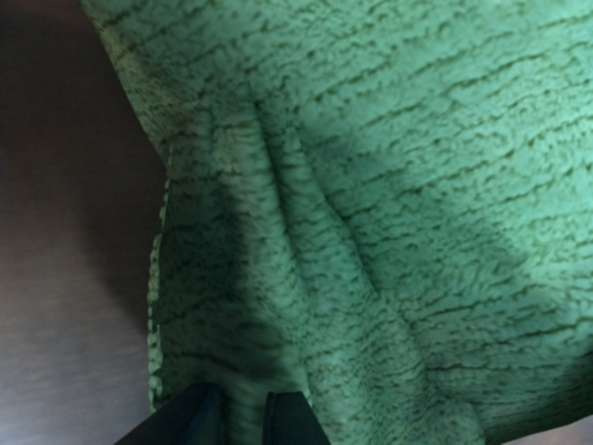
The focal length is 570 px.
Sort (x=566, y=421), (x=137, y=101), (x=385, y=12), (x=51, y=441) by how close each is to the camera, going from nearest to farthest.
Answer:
(x=385, y=12), (x=137, y=101), (x=566, y=421), (x=51, y=441)

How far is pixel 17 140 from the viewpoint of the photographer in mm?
169

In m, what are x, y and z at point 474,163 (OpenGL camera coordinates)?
(0.030, 0.010, -0.098)

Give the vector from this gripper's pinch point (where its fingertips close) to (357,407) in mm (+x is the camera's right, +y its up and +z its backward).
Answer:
(20, -3, -12)

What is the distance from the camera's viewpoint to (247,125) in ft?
0.325

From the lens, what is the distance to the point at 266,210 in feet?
0.335

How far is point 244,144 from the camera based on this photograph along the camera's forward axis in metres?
0.100

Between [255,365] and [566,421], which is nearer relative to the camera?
[255,365]

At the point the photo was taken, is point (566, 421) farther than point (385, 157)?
Yes

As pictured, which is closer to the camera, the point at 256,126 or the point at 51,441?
the point at 256,126

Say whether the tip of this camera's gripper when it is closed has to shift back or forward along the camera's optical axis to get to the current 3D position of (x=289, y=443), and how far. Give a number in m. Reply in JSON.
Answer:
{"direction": "back", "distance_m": 0.028}

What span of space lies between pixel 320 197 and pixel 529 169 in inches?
1.43

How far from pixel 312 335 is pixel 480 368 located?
4.1 cm

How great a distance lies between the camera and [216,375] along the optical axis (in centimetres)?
9.6

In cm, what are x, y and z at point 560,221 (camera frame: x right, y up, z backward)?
(4.8, 0.0, -10.4)

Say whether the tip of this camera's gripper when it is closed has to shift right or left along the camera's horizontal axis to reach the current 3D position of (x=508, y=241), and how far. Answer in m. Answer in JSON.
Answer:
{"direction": "right", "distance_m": 0.047}

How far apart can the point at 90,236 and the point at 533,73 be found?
141 millimetres

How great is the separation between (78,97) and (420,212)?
0.405ft

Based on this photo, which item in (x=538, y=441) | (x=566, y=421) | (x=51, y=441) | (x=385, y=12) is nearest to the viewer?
(x=385, y=12)

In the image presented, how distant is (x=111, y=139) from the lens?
18.5 centimetres

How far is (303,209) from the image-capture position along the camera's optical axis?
0.340ft

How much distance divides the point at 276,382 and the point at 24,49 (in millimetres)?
135

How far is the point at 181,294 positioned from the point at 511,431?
9.1 centimetres

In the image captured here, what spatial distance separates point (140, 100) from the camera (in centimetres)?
11.8

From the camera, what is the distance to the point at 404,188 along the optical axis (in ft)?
0.332

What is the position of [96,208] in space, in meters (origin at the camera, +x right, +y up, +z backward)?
(-0.064, 0.005, -0.184)

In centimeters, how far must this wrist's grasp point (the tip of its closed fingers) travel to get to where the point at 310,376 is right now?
1.5
